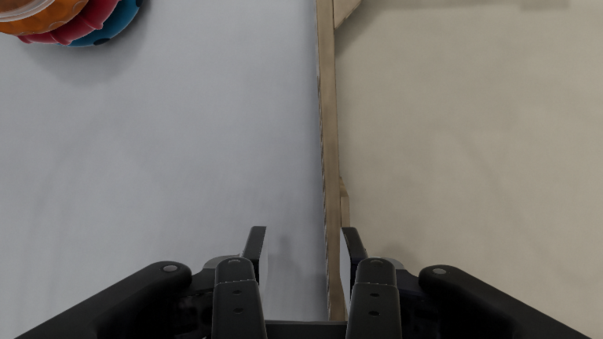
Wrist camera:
Which sits in front relative to the camera, point <503, 263> or point <331, 238>? Tell me briefly.
The nearer to the camera, of point <503, 263> and point <331, 238>, is point <331, 238>.
Guess how far point <186, 35> is from the lens. Tell me briefly.
In camera coordinates, point <186, 35> has a depth of 288 millimetres.
Camera-to-point <61, 167> range? Tell me briefly.
The camera sees point <61, 167> at a depth of 308 millimetres.
Camera distance of point <376, 34>? Tell me briefly.
The z-distance from the camera to point <376, 34> is 285 millimetres.
Camera distance of point <413, 133>? Tell me briefly.
Looking through the camera, point <413, 133> is about 298 millimetres away.
